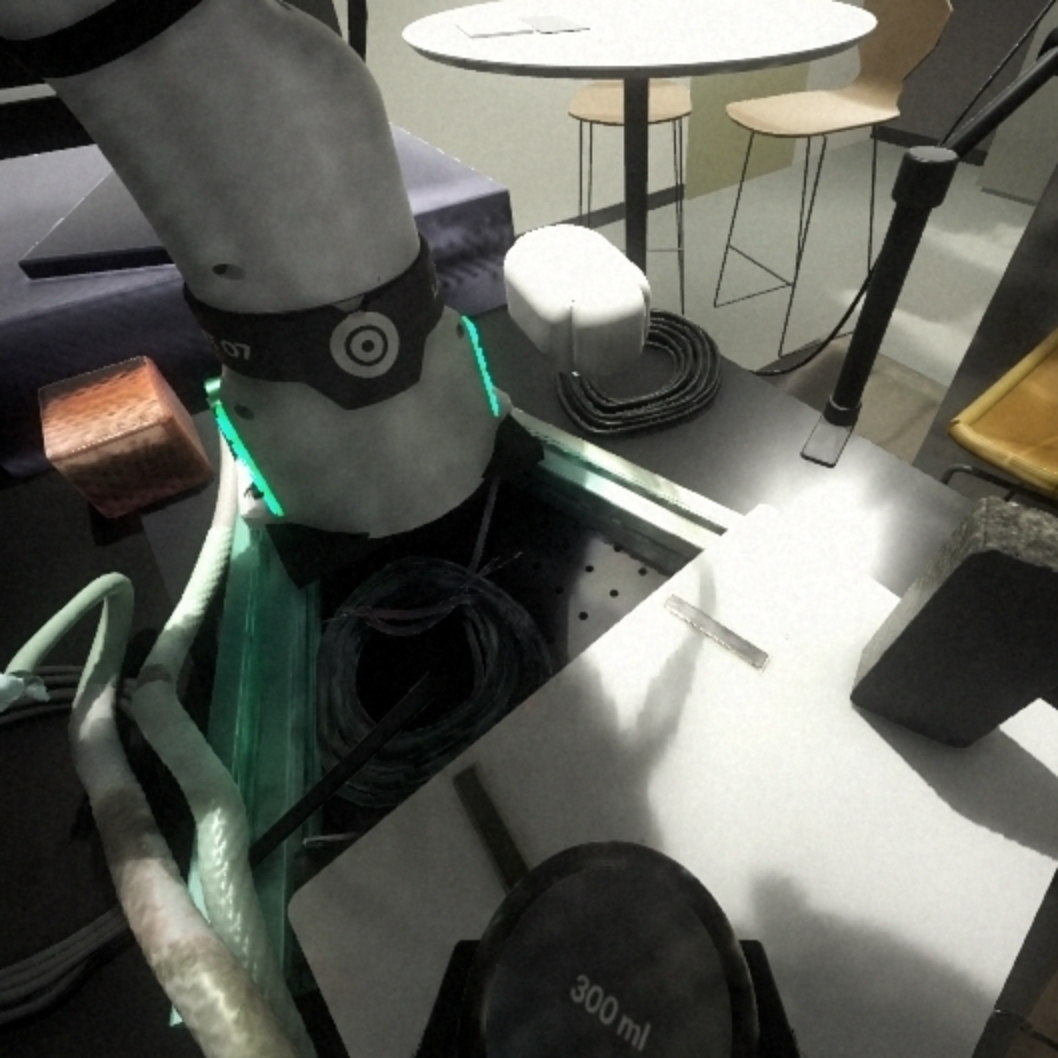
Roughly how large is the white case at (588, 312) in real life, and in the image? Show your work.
Actual span: about 15.6 cm
Edges: (516, 240), (635, 359)
Span in the image = sqrt((635 - 516)^2 + (359 - 240)^2) = 168 px
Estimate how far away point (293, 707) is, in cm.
28.3
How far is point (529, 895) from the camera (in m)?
0.119
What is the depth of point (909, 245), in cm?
38.0
